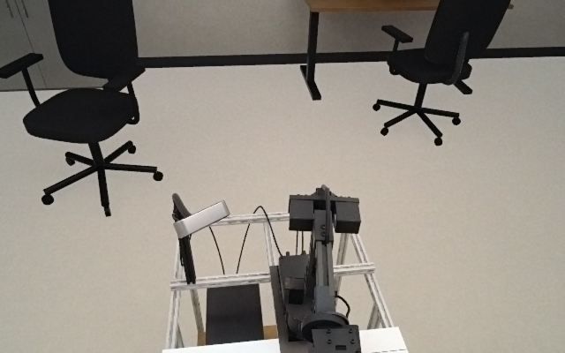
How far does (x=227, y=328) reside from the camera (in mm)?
1121

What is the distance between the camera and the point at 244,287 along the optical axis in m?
1.23

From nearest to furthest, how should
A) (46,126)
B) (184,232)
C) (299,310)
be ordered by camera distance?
(184,232), (299,310), (46,126)

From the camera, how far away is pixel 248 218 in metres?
1.14

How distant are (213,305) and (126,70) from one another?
1311mm

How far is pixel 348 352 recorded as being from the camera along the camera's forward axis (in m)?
0.41

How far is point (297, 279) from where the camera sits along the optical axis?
79.4cm

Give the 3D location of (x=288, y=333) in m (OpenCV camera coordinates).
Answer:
(0.012, 0.323, 0.831)

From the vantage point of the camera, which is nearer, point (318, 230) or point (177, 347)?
point (318, 230)

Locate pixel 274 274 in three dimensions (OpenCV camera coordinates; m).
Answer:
(-0.020, 0.237, 0.973)

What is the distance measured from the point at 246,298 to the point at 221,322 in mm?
104

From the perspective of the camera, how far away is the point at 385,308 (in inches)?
36.82

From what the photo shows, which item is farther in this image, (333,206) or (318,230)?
(333,206)

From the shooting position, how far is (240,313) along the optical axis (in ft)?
3.80

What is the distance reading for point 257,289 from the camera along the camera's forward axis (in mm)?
1228

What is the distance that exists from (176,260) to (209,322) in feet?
0.75

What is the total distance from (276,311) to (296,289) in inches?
5.85

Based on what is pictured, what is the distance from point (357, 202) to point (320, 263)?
5.18 inches

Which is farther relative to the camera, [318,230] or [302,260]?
[302,260]

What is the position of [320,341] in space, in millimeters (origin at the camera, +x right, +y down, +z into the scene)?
(40, 172, 419)

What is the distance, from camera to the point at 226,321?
3.734 feet

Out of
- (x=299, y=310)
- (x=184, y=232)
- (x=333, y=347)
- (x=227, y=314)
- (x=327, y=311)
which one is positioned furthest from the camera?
(x=227, y=314)

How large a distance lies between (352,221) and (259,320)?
686mm
